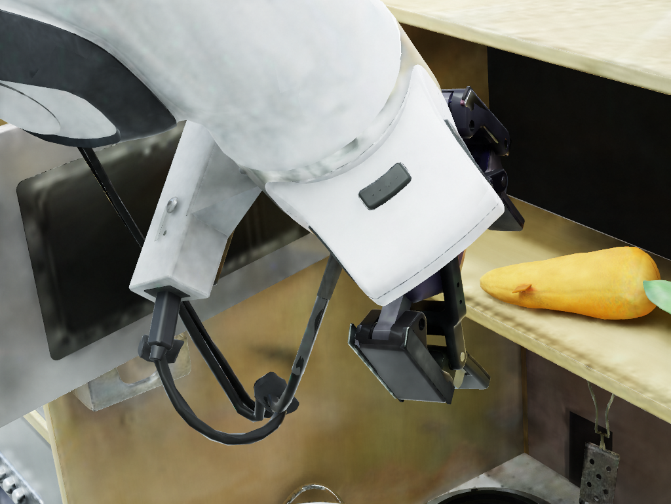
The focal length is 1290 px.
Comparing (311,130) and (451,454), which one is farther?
(451,454)

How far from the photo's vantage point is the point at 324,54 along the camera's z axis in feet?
1.500

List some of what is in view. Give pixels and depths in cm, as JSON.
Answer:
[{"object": "hanging spatula", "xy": [595, 451], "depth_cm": 89.0}, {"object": "toy carrot", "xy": [583, 285], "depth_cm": 74.0}]

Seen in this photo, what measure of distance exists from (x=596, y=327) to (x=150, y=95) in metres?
0.363

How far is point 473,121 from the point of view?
2.060 feet

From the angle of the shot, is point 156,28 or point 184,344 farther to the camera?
point 184,344

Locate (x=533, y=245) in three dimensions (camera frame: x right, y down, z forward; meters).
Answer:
(0.132, -0.004, 0.857)

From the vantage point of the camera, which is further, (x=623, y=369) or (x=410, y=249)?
(x=623, y=369)

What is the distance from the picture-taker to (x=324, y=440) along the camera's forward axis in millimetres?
933

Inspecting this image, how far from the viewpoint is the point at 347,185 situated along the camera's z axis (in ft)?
1.637

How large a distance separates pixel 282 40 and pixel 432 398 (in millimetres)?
230

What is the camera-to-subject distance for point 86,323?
719mm

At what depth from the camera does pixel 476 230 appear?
1.607 feet

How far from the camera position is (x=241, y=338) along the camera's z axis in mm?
862

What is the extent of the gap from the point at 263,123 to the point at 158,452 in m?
0.425

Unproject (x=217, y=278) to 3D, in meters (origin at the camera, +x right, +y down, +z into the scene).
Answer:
(-0.053, 0.012, 0.580)

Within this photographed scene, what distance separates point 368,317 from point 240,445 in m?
0.326

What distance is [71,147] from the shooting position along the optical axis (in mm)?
684
